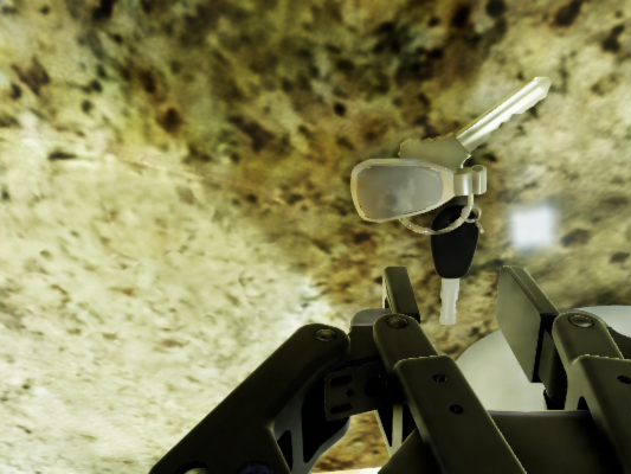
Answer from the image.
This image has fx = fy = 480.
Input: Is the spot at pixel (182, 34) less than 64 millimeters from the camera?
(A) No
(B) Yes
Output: A
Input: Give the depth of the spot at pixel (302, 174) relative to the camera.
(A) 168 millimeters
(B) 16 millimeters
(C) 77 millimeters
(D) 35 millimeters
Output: A
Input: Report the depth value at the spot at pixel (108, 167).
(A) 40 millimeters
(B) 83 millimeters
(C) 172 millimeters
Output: C
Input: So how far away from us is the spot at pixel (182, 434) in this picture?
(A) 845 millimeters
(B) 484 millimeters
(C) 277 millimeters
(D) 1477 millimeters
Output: C
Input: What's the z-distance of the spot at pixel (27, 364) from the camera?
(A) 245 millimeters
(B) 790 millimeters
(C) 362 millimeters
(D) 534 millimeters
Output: A
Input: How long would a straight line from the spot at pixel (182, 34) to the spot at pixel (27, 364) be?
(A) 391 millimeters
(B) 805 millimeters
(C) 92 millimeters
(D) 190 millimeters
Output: D
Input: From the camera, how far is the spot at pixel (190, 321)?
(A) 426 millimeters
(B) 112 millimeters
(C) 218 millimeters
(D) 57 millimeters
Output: C
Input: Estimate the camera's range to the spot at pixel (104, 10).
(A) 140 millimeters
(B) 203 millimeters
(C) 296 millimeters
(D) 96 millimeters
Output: A
